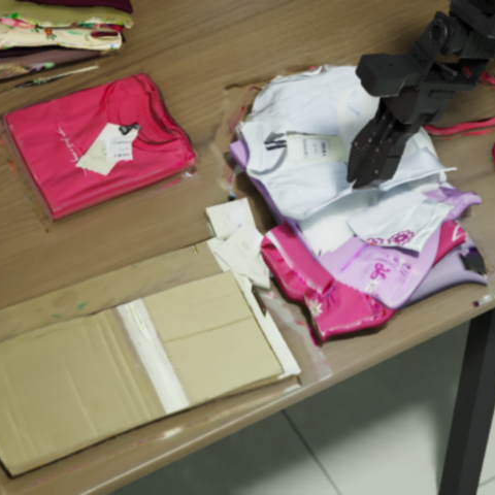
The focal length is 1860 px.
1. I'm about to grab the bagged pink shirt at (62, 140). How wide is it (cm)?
23
